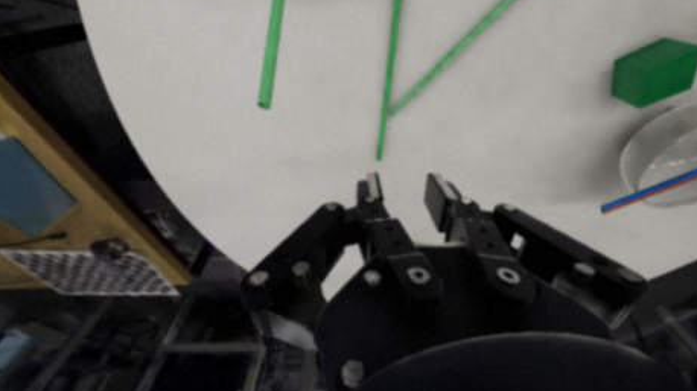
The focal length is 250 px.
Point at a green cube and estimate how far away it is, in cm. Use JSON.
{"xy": [652, 70], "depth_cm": 28.2}
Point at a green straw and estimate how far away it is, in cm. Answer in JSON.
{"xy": [391, 54], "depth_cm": 31.0}
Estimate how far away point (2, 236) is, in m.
0.571
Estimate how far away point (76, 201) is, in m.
0.490
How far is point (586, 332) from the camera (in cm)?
6.8
